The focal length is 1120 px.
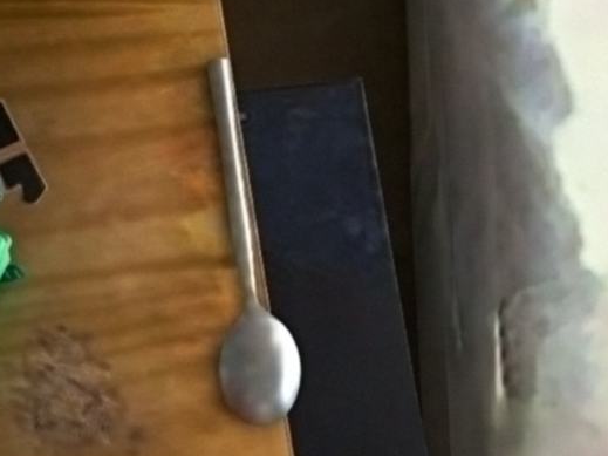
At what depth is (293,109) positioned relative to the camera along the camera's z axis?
1061mm

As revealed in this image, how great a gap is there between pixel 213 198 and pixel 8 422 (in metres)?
0.125

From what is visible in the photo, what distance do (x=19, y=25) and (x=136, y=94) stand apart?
5.8 centimetres

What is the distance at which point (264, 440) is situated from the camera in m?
0.484

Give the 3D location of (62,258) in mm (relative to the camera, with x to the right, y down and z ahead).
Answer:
(-102, 13, 481)

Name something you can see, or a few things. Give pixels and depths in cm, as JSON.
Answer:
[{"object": "silver spoon", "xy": [260, 338], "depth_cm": 47.5}]

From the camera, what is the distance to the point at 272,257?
1.039m

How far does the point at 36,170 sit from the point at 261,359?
0.411 feet

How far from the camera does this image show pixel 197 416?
481 millimetres

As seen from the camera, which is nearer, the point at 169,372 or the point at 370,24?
the point at 169,372

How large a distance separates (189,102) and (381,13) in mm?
1053

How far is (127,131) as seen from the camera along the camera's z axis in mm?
492

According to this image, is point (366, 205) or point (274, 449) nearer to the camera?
point (274, 449)

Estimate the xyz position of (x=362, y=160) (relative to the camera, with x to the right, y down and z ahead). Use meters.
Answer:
(0.056, -0.065, 1.066)

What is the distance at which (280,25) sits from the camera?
1487 millimetres

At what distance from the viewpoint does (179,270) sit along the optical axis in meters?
0.488

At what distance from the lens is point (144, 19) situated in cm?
50.1

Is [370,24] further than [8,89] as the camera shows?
Yes
